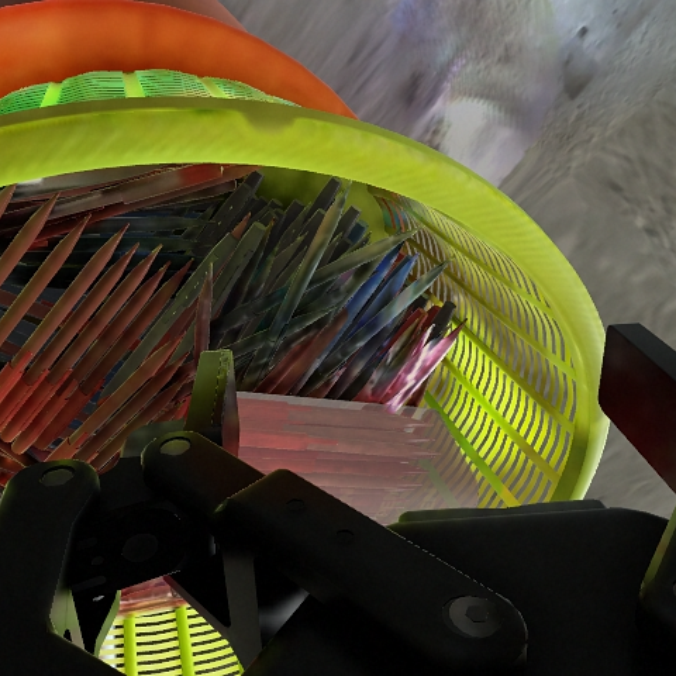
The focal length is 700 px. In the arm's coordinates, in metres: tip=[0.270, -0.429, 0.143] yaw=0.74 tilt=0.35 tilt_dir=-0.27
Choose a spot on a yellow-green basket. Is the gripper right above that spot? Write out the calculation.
Yellow-green basket: at (127, 128)
Where the gripper would land: (238, 48)
Error right in the picture ≈ -0.057 m
Error up in the picture ≈ 0.041 m, ignoring height (the point only appears below the landing spot because of the viewpoint)
Picture right, in the arm's axes = (cos(yaw), sin(yaw)) = (cos(0.74), sin(0.74)) = (0.738, 0.674)
Picture up, in the arm's axes = (-sin(yaw), cos(yaw)) = (-0.674, 0.738)
Move = error right × picture right + error up × picture up = -0.057 × (0.738, 0.674) + 0.041 × (-0.674, 0.738) = (-0.070, -0.008) m
Goal = tip + move = (0.270, -0.429) + (-0.070, -0.008) = (0.200, -0.437) m
Length of the move = √((-0.070)² + (-0.008)²) = 0.070 m
Lined up (within 0.02 m)? 0.070 ≥ 0.02, so no
